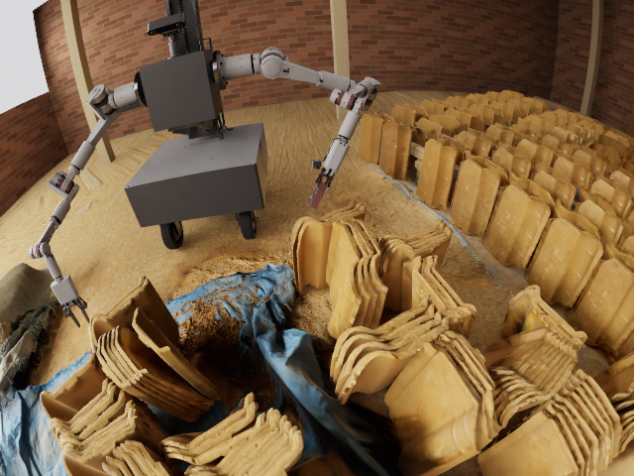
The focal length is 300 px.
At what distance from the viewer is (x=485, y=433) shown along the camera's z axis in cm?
38.2

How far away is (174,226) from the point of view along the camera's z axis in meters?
1.210

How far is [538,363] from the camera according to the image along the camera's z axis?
45.2cm

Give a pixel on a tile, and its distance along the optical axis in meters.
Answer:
(436,414), 0.497 meters

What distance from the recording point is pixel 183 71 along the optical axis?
88.9cm

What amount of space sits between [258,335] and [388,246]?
0.457 meters

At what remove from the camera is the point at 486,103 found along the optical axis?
6.173 feet

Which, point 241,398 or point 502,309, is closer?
point 241,398

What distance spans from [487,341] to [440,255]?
13.52 inches

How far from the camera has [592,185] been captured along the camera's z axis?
0.935 meters

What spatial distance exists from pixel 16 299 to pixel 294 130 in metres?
2.391

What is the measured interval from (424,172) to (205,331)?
1.211m

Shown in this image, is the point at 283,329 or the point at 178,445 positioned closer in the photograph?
the point at 178,445

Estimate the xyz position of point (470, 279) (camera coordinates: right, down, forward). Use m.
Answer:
(0.588, 0.158, 1.024)

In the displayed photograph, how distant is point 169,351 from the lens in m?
0.521

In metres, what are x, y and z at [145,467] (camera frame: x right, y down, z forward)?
(-0.288, 0.384, 0.329)

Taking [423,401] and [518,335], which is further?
[518,335]

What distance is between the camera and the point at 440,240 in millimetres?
764
